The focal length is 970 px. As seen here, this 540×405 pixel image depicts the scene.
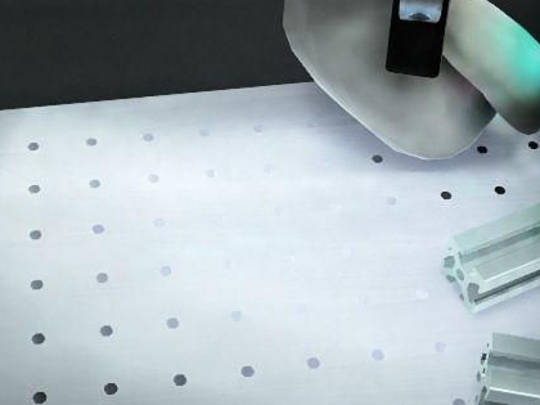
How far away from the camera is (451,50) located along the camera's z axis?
394 millimetres

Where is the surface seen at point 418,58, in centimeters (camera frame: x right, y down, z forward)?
(5.9, -5.7, 38.1)

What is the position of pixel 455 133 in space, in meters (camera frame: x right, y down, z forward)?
(0.082, -0.031, 0.425)

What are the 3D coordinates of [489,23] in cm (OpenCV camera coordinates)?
(8.9, -7.2, 39.0)

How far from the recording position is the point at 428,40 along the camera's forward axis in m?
0.377

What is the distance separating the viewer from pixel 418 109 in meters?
0.408

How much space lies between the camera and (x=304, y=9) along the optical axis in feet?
1.351

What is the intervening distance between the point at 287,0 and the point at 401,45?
2.66 inches

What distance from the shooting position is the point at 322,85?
0.432 meters

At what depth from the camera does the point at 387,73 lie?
402mm

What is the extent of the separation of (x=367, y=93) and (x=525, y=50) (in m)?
0.067

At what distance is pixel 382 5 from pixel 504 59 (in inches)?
2.16

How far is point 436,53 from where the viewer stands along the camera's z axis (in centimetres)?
37.9

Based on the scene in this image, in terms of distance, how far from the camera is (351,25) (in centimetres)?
40.2

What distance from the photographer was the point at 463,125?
42.5 cm
